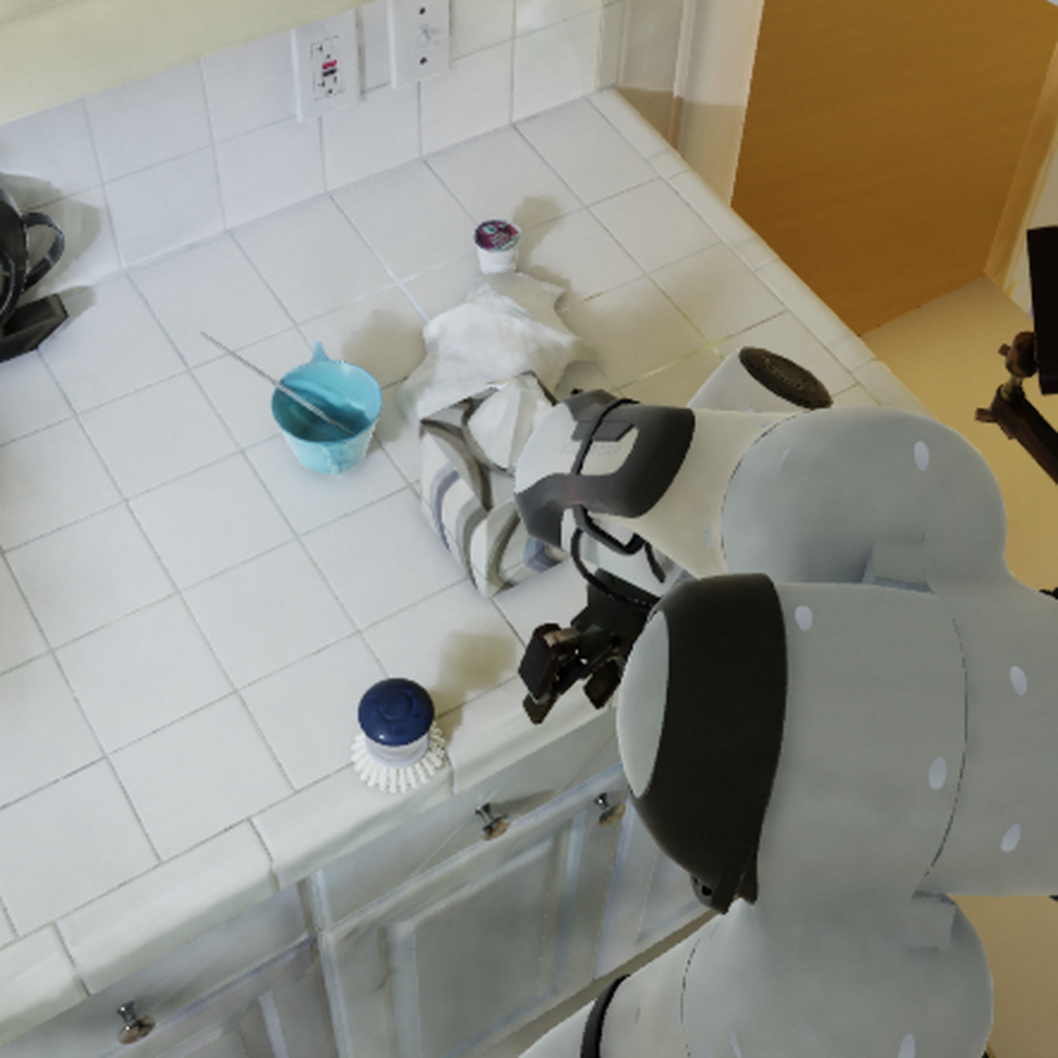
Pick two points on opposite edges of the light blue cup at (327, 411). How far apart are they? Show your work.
True size ≈ 9.9 cm
Edges: (293, 451), (364, 370)
Apparent size = √((364 - 293)² + (451 - 370)²) = 108 px
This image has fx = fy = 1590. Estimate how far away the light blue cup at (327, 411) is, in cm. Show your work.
Distance from the camera = focal length × true size / apparent size = 1590 × 9.9 / 108 = 145.8 cm
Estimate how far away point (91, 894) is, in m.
1.187
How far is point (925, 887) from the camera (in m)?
0.573
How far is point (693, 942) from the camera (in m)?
0.685
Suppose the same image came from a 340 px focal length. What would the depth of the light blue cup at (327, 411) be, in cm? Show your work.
Distance from the camera = focal length × true size / apparent size = 340 × 9.9 / 108 = 31.2 cm
